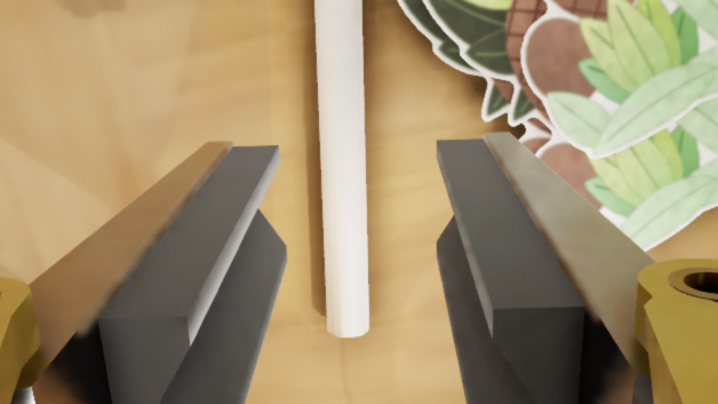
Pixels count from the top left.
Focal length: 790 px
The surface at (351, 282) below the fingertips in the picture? Yes.
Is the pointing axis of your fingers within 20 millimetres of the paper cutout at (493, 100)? No.
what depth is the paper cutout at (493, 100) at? Looks like 189 millimetres.
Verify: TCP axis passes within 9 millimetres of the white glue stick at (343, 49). No.
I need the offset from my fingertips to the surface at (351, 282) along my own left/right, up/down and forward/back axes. Move the gripper 3 millimetres to the left, 37 millimetres down and 58 millimetres forward.
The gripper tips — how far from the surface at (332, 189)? The fingertips are 63 millimetres from the surface at (332, 189).
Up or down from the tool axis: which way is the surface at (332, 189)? To aim directly at the surface at (332, 189), the end effector must shift, in its own frame, down.
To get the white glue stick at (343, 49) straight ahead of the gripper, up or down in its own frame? For pointing at the white glue stick at (343, 49), the required vertical shift in the gripper frame is up.
